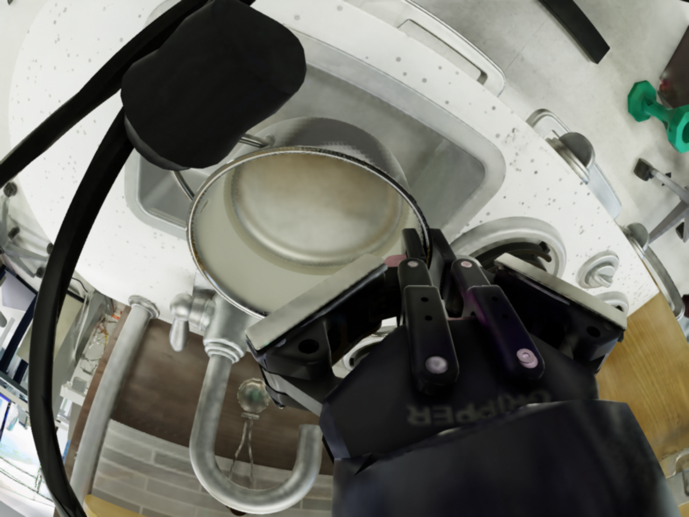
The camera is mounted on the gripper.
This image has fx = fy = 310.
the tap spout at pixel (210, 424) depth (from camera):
187 mm
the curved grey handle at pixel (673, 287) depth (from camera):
268 mm
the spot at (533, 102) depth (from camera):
617 mm
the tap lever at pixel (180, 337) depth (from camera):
253 mm
